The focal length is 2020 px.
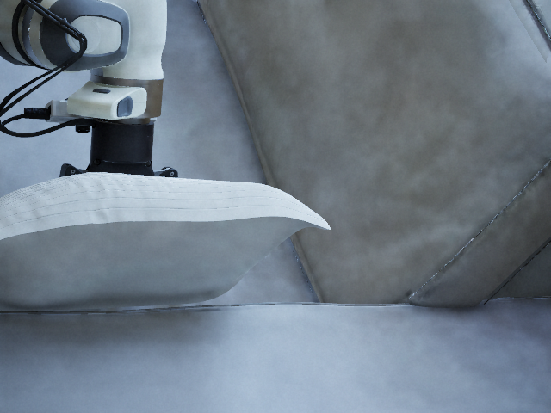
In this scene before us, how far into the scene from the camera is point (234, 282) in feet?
7.93

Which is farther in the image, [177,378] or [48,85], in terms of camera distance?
[48,85]

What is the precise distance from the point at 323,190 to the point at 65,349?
48.8 cm

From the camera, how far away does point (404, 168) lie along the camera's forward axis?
8.144ft

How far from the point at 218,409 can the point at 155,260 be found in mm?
179

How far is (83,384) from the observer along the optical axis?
221.9cm

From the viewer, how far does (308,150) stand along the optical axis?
2650 millimetres

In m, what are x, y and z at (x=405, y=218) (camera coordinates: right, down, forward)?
(0.157, 0.015, 2.458)

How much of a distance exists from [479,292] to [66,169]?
0.52m

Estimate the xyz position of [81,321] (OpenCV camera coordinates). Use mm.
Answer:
(-220, 130, 2296)

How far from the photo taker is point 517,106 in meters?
2.39

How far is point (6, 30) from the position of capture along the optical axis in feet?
7.88

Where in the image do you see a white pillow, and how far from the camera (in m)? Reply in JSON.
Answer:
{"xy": [123, 260], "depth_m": 2.236}

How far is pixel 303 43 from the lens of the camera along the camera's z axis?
2.73 m

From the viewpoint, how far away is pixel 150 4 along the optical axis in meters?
2.39

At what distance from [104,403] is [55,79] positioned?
0.71 meters

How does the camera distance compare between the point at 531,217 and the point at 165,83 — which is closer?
the point at 531,217
